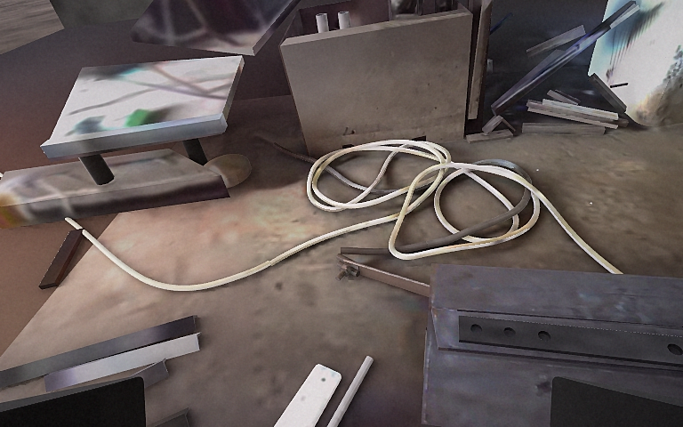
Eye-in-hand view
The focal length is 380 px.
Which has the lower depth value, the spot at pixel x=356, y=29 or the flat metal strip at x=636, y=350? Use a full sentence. Looking at the spot at pixel x=356, y=29 and the flat metal strip at x=636, y=350, what sits nearer the lens is the flat metal strip at x=636, y=350.
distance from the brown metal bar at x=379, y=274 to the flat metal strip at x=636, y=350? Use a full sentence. A string stretched from the brown metal bar at x=379, y=274 to the flat metal strip at x=636, y=350 would measure 327 mm.
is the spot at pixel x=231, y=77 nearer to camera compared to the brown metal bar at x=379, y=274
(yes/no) No.
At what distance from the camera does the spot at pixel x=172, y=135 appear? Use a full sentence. As far as I can tell, the spot at pixel x=172, y=135 is 647 mm from the camera.
